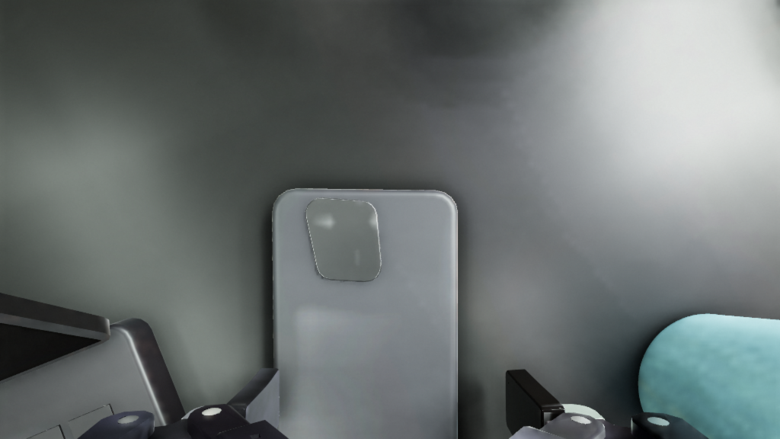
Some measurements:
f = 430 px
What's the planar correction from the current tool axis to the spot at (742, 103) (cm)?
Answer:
Move 14.8 centimeters right and 11.6 centimeters up.
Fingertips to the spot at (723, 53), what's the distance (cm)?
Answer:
It measures 19.6 centimeters.
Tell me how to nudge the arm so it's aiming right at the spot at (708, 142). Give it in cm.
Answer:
Jog 13.3 centimeters right and 9.9 centimeters up.
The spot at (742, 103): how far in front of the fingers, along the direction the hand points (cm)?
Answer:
That'd be 0.5 centimeters.
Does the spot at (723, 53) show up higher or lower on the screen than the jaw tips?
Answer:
The spot at (723, 53) is higher in the picture.
